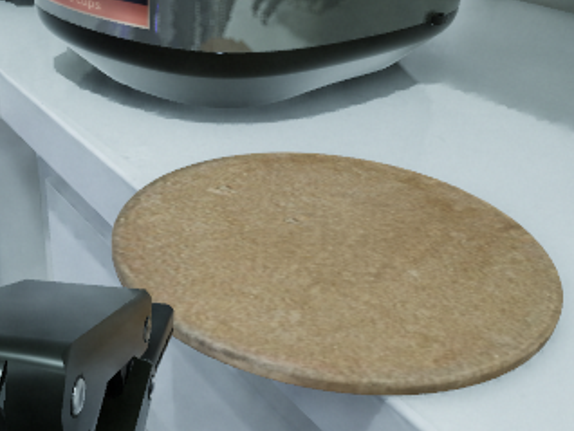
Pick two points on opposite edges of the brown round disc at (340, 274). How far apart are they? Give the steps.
True span ≈ 17.7 cm
Endpoints: (111, 236), (561, 311)
Span in the image = √((561 - 111)² + (311 - 236)²) = 456 px
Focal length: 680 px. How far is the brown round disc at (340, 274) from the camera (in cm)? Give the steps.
Distance = focal length · true span / span in the image = 680 · 17.7 / 456 = 26.4 cm
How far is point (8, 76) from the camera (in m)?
0.470
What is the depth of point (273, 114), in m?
0.433
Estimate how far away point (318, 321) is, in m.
0.240
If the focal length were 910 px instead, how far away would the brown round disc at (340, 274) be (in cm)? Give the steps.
Distance = focal length · true span / span in the image = 910 · 17.7 / 456 = 35.3 cm
